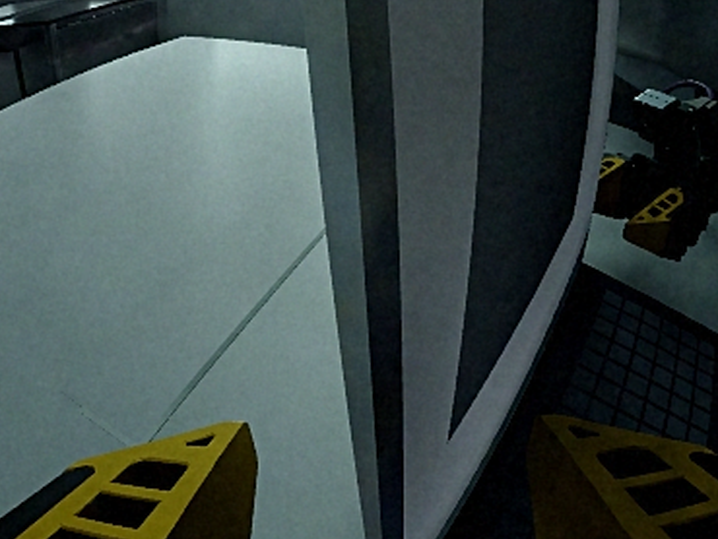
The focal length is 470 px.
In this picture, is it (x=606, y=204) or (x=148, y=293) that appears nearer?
(x=148, y=293)

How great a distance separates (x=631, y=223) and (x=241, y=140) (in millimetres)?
423

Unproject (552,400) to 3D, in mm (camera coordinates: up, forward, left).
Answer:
(-83, 270, -122)

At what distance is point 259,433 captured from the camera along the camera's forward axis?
0.812ft

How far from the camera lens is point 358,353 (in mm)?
68

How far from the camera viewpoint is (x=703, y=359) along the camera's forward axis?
304mm

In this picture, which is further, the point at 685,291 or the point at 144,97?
the point at 144,97

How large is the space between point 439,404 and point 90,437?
0.729 feet

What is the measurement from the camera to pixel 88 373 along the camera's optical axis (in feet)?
0.849

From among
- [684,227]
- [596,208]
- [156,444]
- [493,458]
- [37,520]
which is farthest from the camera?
[596,208]

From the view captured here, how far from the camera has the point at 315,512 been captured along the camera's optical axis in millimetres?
215

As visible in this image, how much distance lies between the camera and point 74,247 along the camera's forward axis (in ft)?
1.152

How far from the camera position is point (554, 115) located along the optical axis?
0.127 m

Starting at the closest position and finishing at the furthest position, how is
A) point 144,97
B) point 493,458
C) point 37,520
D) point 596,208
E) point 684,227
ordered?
point 37,520 < point 493,458 < point 684,227 < point 596,208 < point 144,97

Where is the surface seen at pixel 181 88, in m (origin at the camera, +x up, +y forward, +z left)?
(0.287, 0.664, 0.281)

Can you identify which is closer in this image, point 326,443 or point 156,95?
point 326,443

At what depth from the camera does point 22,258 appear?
13.08 inches

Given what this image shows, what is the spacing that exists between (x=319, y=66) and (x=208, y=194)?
0.411 m

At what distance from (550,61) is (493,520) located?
20.9cm

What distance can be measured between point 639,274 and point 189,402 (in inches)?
16.12

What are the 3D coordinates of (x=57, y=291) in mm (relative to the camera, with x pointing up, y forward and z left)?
(-17, 310, 234)

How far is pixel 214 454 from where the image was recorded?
0.240 feet

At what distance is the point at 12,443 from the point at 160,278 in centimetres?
16.6
